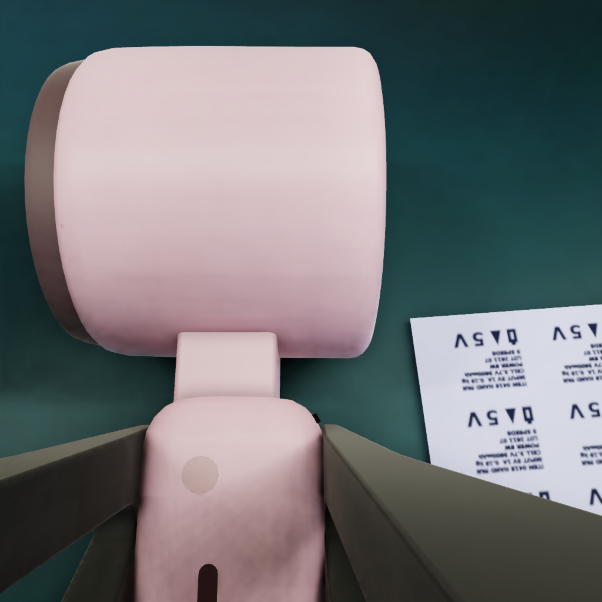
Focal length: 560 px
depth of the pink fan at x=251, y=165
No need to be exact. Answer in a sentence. Looking through the camera, the pink fan at x=251, y=165 is about 8 centimeters away.
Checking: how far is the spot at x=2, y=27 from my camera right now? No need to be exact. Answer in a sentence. From the lens, the spot at x=2, y=27 is about 17 centimeters away.
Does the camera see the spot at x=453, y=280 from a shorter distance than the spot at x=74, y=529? nope
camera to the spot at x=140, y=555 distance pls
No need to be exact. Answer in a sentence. The picture puts the spot at x=140, y=555 at a depth of 8 centimeters.
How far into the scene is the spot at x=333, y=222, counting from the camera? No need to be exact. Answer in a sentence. In this image, the depth of the spot at x=333, y=222 is roughly 9 centimeters.
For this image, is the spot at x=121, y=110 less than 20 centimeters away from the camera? yep
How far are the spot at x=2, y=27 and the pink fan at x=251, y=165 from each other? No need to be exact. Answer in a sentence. A string stretched from the spot at x=2, y=27 to the pink fan at x=251, y=165 would measure 13 centimeters.
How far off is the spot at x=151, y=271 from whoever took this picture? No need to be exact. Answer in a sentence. From the lens, the spot at x=151, y=271 is about 9 centimeters away.
